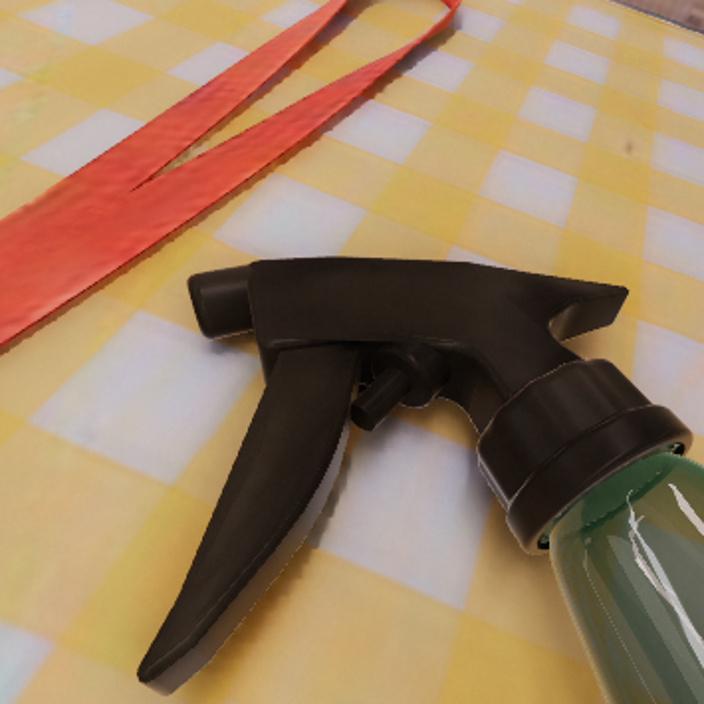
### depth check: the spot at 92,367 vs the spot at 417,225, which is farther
The spot at 417,225

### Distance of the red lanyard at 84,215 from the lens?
Roughly 12.3 centimetres

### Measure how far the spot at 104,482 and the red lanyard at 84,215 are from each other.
Roughly 6.7 centimetres

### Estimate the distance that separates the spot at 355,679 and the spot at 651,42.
Roughly 31.3 centimetres

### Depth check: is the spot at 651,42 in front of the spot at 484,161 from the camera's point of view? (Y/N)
N

